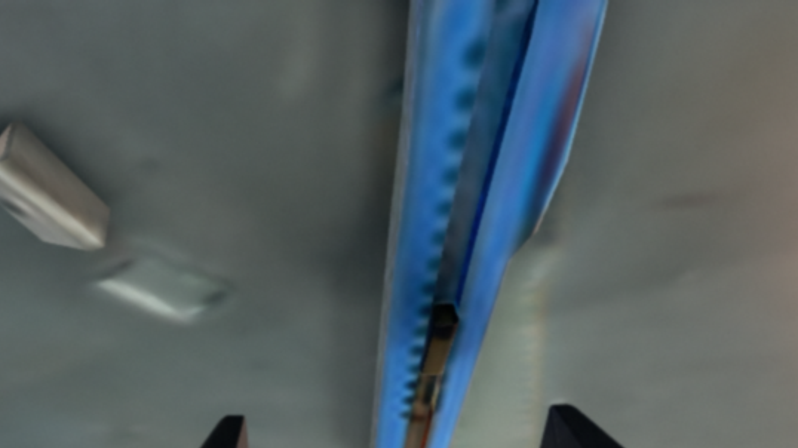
### is the gripper right of the spot at column 2, row 407
Yes

### distance from fingertips to the spot at column 760, row 384 in mm?
Roughly 78 mm

### Does the extended centerline of the gripper come within 30 mm of the spot at column 651, row 389?
No

### How far past the fingertips, in the pointing direction, is the spot at column 651, row 389 in mm?
Roughly 28 mm

